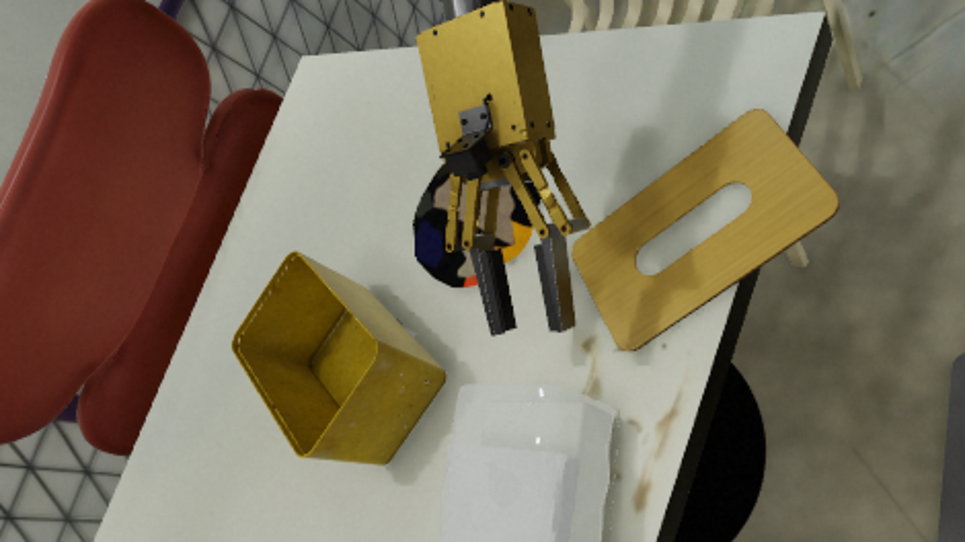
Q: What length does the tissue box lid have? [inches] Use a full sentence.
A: The actual length of the tissue box lid is close to 8.2 inches.
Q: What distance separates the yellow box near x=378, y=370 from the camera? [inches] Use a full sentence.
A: From the lens, the yellow box near x=378, y=370 is about 22.8 inches away.
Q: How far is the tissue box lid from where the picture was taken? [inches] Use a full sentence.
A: From the lens, the tissue box lid is about 20.1 inches away.
